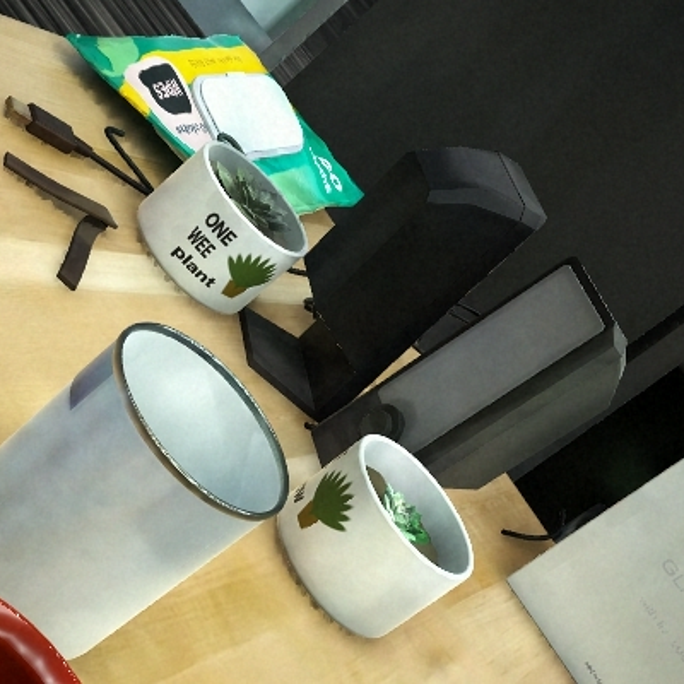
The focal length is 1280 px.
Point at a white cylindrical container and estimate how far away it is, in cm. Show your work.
Pixel: (40, 508)
Edge pixels: (32, 417), (182, 579)
Apparent size = √((182 - 32)² + (579 - 417)²) = 221 px
Real size ≈ 6.8 cm
Distance from the camera = focal length · real size / apparent size = 1280 · 6.8 / 221 = 39.4 cm
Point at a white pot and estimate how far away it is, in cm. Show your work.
Pixel: (371, 548)
Edge pixels: (321, 470), (424, 607)
Apparent size = √((424 - 321)² + (607 - 470)²) = 171 px
Real size ≈ 7.8 cm
Distance from the camera = focal length · real size / apparent size = 1280 · 7.8 / 171 = 58.4 cm
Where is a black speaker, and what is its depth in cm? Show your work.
Pixel: (479, 392)
Edge pixels: (437, 343), (518, 465)
Apparent size = √((518 - 437)² + (465 - 343)²) = 146 px
Real size ≈ 7.7 cm
Distance from the camera = focal length · real size / apparent size = 1280 · 7.7 / 146 = 67.5 cm
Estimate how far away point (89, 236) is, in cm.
63.5
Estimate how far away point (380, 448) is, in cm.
62.4
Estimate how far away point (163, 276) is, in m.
0.680
